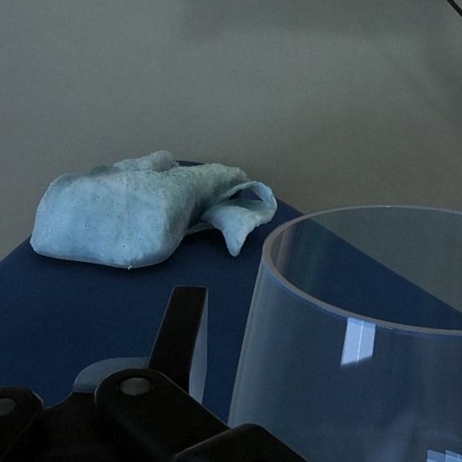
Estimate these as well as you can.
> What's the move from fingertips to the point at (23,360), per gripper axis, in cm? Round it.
From the current fingertip position, the point at (23,360) is reached by moving 14 cm left, 10 cm down and 14 cm forward.
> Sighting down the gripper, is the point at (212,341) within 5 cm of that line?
No.
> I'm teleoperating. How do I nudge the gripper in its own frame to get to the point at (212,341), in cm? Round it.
The hand-frame displacement from the fingertips to the point at (212,341) is 6 cm left, 9 cm down and 16 cm forward.
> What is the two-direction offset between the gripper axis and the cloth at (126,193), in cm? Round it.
Aligning the claw with the cloth at (126,193) in the end effector's frame takes 11 cm left and 5 cm down.
